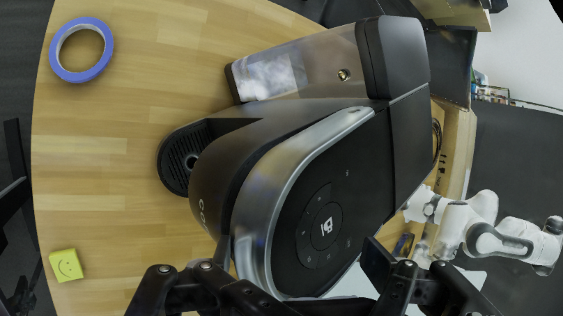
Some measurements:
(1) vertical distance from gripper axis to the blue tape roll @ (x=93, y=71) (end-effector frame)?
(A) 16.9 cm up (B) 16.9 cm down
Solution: A
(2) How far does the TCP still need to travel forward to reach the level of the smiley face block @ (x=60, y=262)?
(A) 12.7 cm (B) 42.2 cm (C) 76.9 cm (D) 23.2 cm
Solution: A
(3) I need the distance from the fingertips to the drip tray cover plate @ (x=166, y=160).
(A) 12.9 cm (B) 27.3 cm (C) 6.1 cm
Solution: B
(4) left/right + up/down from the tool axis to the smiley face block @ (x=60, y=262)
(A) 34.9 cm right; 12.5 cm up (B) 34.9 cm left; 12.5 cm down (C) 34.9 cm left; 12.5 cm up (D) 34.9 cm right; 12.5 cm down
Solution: B
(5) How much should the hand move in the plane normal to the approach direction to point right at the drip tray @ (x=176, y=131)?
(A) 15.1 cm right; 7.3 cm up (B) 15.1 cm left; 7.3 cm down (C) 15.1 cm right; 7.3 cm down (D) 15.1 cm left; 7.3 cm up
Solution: D
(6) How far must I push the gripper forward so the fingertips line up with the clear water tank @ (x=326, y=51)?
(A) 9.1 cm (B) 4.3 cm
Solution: A
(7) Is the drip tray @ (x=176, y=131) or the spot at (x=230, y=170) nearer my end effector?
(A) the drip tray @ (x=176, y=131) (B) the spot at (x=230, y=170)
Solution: B
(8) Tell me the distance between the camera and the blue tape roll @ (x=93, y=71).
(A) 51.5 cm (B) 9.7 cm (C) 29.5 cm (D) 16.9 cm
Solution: C
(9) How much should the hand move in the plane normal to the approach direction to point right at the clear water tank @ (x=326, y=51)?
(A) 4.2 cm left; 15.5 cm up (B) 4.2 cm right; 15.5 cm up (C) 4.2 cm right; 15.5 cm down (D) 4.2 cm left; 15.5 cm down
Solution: B
